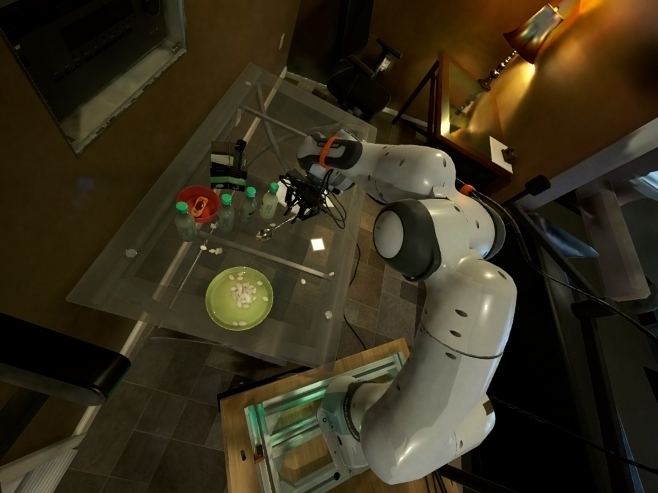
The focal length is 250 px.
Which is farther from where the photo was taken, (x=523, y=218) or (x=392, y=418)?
(x=523, y=218)

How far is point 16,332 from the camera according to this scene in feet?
0.658

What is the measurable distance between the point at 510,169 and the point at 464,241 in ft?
6.218

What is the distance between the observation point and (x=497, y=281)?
0.307 metres

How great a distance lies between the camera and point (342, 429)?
608 millimetres

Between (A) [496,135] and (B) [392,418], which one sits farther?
(A) [496,135]

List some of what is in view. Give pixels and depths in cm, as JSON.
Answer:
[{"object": "office chair", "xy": [349, 41], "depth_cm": 187.5}, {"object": "green plate", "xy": [216, 308], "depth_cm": 71.3}, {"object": "bottle", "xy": [186, 227], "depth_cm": 68.7}, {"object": "box", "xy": [226, 174], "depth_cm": 82.0}]

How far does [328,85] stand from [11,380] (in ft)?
7.585

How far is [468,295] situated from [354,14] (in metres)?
2.248

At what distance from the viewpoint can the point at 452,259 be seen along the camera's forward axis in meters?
0.337

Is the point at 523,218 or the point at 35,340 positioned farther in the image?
the point at 523,218

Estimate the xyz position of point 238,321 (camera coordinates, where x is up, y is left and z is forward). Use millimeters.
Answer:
(-213, 256, 720)

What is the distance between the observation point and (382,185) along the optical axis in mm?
453

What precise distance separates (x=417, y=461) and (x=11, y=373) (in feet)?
1.473

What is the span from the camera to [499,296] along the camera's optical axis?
0.302m

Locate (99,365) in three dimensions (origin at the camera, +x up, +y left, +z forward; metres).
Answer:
(-0.100, 0.191, 0.212)

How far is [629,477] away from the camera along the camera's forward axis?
0.460m

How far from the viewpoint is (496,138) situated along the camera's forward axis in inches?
75.89
